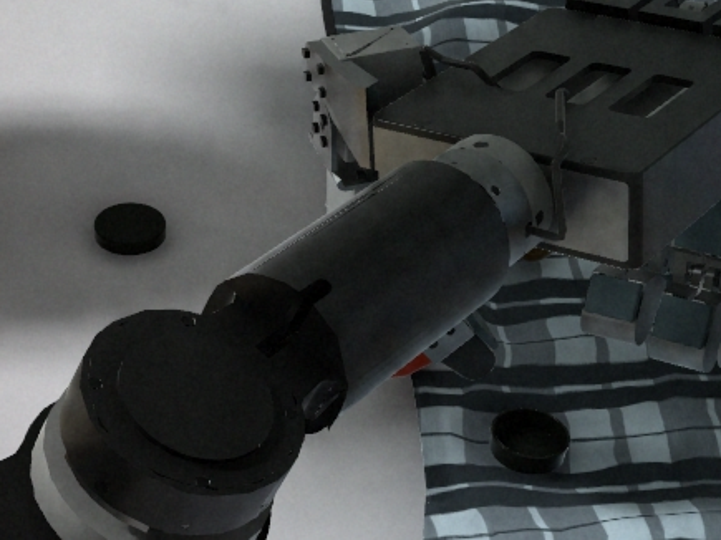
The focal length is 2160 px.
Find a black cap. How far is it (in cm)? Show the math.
Position in the image: (526, 446)
Opposite edges: (490, 435), (568, 446)
Span in the image = √((568 - 490)² + (446 - 435)²) = 79 px
Real span ≈ 3.4 cm
Distance = focal length × real span / span in the image = 2160 × 3.4 / 79 = 93.0 cm
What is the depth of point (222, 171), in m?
1.040
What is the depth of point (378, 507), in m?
0.863
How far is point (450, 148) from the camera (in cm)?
69.2
